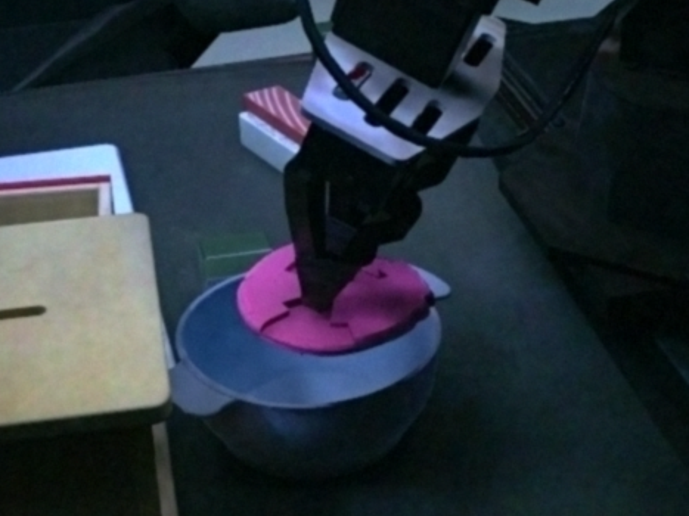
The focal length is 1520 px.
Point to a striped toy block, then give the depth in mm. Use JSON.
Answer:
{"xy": [267, 146], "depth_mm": 957}

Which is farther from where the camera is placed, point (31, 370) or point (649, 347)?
point (649, 347)

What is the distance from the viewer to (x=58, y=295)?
628 mm

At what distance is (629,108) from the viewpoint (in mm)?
789

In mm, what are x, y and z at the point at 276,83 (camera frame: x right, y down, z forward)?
(-48, -123, 1069)

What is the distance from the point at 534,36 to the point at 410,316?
0.55 m

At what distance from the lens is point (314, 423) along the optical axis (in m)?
0.66

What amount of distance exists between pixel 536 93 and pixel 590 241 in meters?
0.22

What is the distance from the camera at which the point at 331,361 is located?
76.4 centimetres

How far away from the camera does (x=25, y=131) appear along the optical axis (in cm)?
101.2

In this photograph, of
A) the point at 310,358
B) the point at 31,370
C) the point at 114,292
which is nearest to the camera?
the point at 31,370

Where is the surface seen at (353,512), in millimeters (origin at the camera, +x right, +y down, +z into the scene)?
(4, 112, 674)

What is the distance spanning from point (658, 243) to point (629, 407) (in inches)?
4.27

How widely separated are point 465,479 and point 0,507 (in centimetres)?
21.6

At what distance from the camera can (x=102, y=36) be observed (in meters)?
1.58

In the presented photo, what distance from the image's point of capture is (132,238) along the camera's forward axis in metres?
0.67

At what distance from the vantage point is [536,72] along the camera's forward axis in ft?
3.53

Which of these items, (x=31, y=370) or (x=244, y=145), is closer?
(x=31, y=370)
